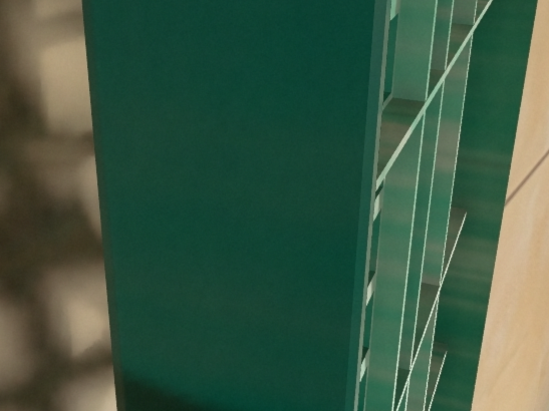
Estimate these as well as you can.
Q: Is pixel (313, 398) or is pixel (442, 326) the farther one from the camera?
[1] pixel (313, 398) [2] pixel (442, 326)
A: 2
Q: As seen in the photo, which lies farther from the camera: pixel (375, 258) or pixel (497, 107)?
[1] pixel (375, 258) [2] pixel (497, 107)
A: 2
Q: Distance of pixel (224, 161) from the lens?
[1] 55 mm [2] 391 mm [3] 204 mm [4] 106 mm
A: 1
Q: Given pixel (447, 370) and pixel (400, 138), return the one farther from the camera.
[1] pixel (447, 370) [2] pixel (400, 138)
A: 1
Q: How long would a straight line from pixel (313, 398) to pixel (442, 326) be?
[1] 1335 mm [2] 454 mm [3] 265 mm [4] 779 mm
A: 3
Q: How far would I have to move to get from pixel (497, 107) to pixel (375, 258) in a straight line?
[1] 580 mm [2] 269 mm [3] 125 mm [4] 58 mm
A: 3
